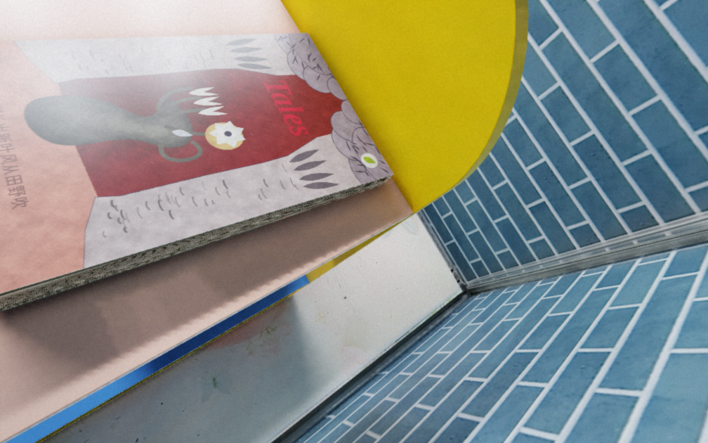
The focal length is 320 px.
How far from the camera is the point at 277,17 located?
0.239 m

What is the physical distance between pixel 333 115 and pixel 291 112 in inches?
1.12

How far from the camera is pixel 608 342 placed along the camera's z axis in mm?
327

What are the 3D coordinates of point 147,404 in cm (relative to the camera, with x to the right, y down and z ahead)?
(-28.6, 25.4, 44.0)

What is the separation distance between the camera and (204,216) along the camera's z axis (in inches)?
5.82

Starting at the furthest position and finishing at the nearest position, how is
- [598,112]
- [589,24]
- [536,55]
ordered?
[536,55], [598,112], [589,24]

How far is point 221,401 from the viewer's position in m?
0.475

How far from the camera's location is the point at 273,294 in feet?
1.379

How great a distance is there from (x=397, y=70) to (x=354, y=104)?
49mm

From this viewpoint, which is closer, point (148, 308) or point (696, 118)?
point (148, 308)

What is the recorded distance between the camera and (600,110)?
1.521ft

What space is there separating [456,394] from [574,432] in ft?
0.517

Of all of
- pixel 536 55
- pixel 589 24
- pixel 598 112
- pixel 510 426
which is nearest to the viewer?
pixel 510 426

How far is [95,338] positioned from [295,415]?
1.507ft

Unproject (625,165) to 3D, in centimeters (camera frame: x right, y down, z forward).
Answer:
(40.3, -8.3, 46.5)

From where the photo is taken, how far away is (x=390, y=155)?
21.9 centimetres

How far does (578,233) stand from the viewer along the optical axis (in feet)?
1.809

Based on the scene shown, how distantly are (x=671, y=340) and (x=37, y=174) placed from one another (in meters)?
0.461

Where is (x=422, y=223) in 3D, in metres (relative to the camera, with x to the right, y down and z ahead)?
(0.166, 0.006, 0.761)

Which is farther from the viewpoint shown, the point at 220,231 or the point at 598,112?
the point at 598,112

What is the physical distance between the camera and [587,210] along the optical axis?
52.7 cm

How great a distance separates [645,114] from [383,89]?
0.446m

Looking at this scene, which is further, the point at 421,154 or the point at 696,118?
the point at 696,118
